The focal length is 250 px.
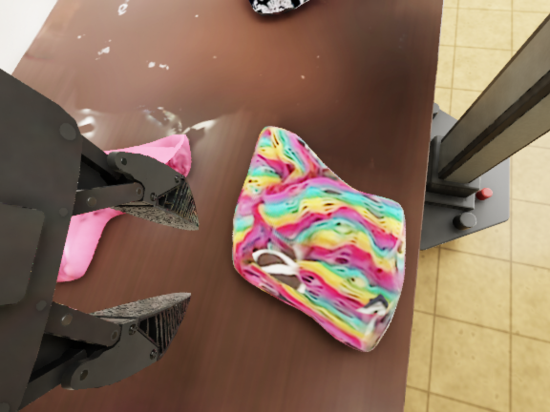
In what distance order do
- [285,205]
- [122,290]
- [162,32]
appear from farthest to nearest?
[162,32] → [122,290] → [285,205]

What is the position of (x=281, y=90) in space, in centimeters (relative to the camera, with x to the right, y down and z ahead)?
(1.3, -19.5, 42.1)

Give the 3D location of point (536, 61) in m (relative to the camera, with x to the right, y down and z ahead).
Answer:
(0.463, -0.255, 0.403)

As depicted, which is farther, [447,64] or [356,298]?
[447,64]

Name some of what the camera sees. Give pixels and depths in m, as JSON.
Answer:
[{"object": "rainbow striped garment", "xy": [292, 215], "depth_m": 0.296}]

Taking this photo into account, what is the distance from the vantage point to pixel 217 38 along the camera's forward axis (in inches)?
18.90

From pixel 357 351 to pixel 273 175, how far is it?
24.2cm

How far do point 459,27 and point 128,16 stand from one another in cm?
170.4

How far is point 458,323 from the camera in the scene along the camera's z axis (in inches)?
37.95

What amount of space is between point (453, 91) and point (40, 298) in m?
1.674

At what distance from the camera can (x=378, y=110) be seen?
378 millimetres

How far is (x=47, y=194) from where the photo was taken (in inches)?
2.70

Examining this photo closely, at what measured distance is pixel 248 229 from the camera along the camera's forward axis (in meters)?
0.319

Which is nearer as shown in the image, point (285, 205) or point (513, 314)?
point (285, 205)

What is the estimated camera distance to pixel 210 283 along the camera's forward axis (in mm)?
353

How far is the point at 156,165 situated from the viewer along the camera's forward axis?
13.4cm

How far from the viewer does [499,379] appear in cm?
88.9

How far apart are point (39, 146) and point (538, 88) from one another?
632 mm
